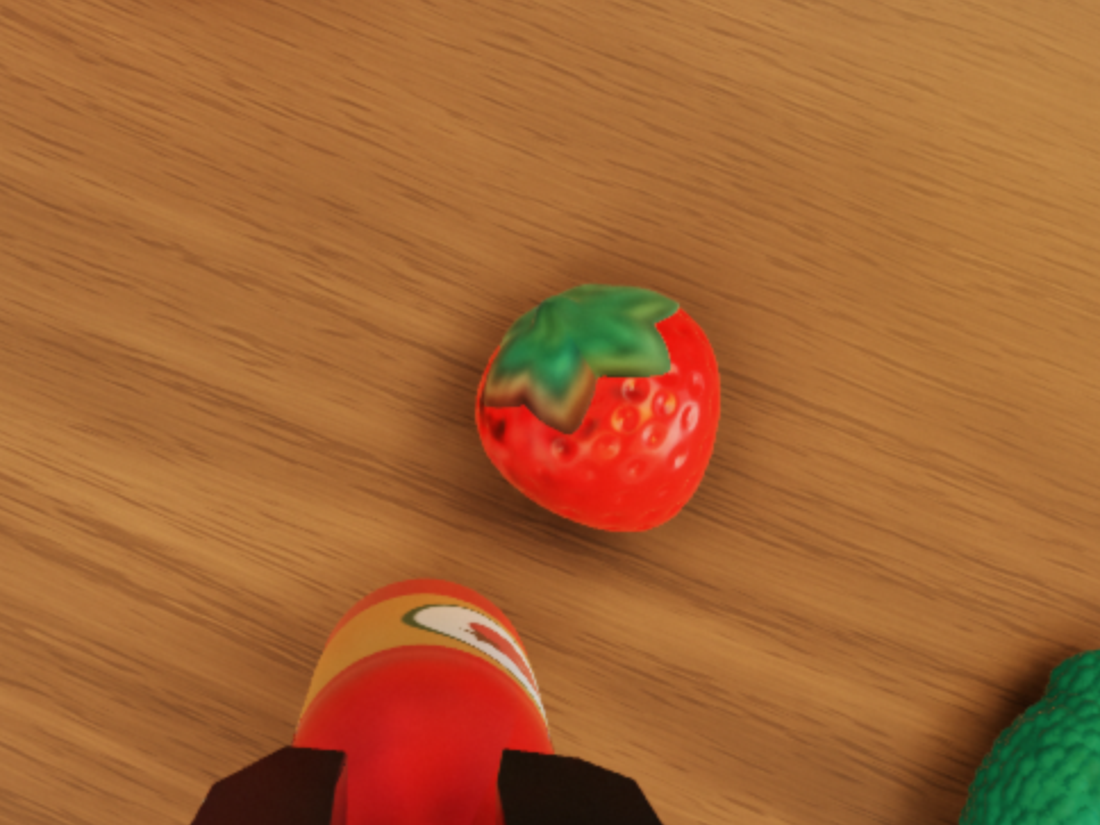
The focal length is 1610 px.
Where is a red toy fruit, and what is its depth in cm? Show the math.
Location: (555, 392)
Edges: (557, 513), (647, 288)
Apparent size = sqrt((647 - 557)^2 + (513 - 288)^2) = 242 px
True size: about 3.7 cm
Depth = focal length * true size / apparent size = 1610 * 3.7 / 242 = 24.6 cm
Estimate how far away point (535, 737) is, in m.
0.178
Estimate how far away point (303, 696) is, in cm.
27.2
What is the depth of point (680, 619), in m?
0.272
